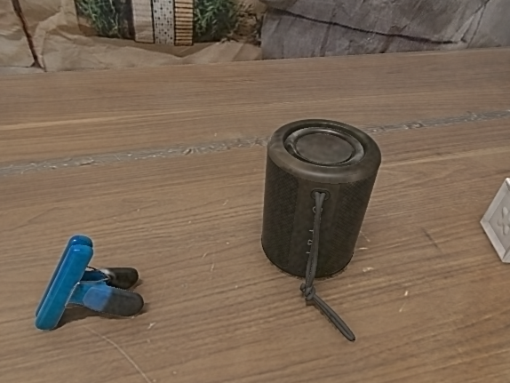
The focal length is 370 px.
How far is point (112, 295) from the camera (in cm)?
25.0
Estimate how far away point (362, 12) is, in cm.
65.3
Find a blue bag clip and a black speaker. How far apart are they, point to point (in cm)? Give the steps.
Blue bag clip: at (114, 283), depth ≈ 27.0 cm
Black speaker: at (314, 243), depth ≈ 25.4 cm
Gap across the image ≈ 14.7 cm
Depth gap = 27.0 − 25.4 = 1.6 cm
Total distance = √(gap across the image² + depth gap²) = √(14.7² + 1.6²) = 14.8 cm
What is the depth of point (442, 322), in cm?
27.5
